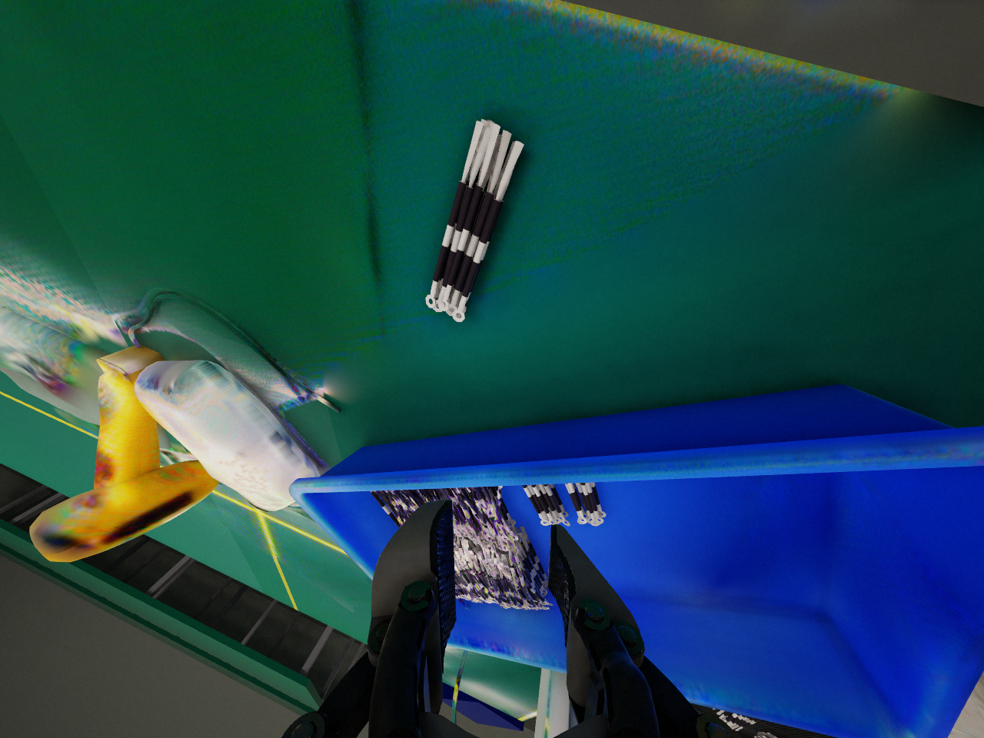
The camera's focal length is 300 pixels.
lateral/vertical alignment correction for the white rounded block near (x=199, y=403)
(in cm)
left: 29.6 cm, then up: 0.6 cm
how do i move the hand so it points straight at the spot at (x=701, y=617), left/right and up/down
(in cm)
right: 19.9 cm, then down: 19.4 cm
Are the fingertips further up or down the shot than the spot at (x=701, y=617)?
up
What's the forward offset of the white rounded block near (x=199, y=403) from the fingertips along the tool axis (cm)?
16.1 cm
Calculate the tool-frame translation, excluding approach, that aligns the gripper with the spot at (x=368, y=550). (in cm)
left: 13.9 cm, then down: 15.9 cm
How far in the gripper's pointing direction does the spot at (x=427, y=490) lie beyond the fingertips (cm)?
13.9 cm
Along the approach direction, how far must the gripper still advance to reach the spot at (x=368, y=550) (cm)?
15.3 cm
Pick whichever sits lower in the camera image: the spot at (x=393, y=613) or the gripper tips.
the spot at (x=393, y=613)
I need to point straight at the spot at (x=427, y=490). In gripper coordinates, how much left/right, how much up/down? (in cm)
left: 6.8 cm, then down: 7.6 cm
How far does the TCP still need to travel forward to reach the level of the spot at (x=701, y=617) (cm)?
10.8 cm
